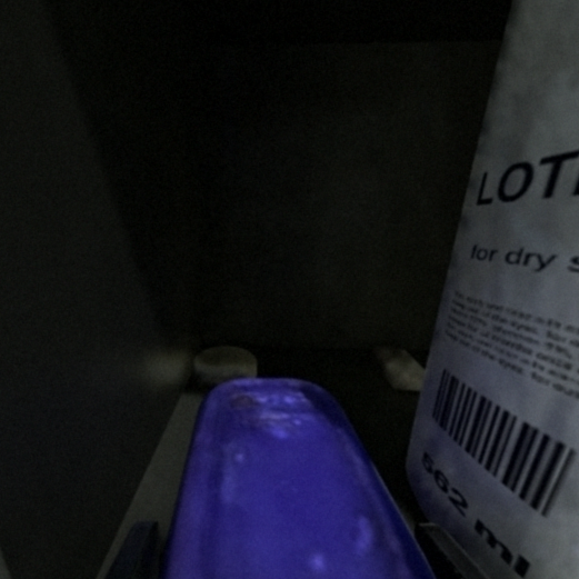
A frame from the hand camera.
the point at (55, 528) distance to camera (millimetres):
50
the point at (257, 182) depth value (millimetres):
214
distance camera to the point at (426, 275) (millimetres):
252
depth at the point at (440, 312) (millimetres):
107
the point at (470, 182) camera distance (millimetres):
99
